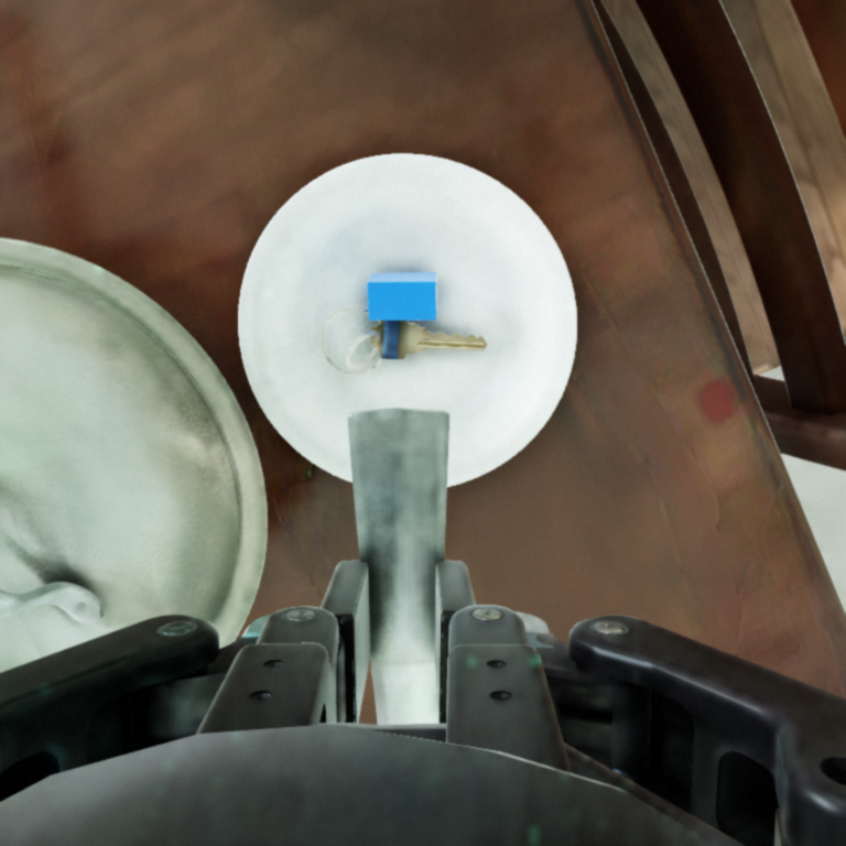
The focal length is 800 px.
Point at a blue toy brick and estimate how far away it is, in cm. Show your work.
Location: (414, 305)
Edge pixels: (367, 296), (437, 296)
Span in the image = 437 - 367 = 70 px
Actual span ≈ 2.8 cm
Distance from the camera = focal length * actual span / span in the image = 800 * 2.8 / 70 = 32.0 cm
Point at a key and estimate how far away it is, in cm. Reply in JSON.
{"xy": [391, 336], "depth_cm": 34.5}
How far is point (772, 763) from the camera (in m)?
0.094
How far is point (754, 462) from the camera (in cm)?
36.7
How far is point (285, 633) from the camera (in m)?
0.120
